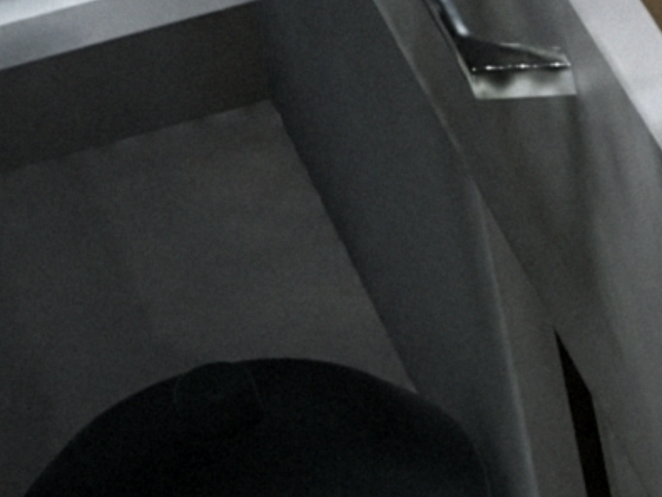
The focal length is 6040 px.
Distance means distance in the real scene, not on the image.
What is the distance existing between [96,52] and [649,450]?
1.113m

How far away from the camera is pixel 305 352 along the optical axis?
2.746m

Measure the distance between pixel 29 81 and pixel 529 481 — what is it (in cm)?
60.8

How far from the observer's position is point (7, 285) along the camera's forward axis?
9.365ft

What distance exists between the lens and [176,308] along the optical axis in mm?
2804

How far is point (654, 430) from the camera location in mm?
1835

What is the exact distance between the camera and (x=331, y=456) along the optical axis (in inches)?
96.34

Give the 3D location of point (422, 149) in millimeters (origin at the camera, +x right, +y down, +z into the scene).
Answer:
(37, -40, 2446)

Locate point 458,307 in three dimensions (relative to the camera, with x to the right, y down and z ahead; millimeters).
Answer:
(52, 24, 2468)

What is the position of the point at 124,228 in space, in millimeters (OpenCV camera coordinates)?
(-98, -10, 2881)

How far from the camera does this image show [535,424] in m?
2.367

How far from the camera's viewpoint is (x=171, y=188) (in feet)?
9.540

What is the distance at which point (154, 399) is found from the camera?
2.513 meters

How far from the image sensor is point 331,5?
8.584 ft
